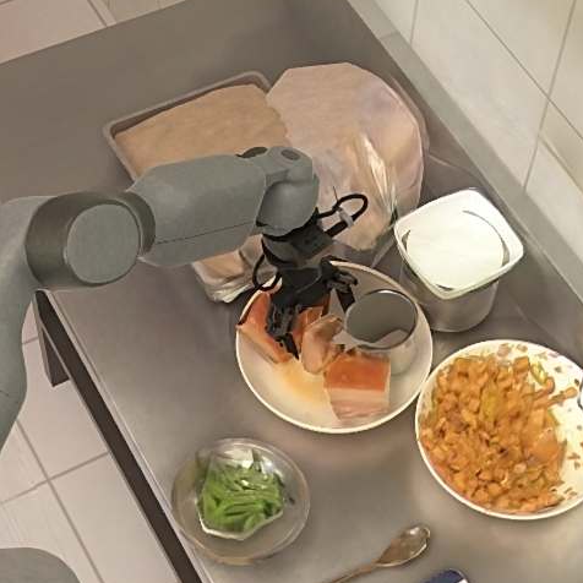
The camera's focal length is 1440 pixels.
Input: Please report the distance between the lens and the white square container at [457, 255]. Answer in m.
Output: The camera is 1.97 m from the white square container at [457, 255].
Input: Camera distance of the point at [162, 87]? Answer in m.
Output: That's 2.23 m.
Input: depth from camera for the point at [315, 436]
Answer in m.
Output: 1.90 m or so.
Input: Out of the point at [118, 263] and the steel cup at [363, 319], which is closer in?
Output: The point at [118, 263] is nearer.
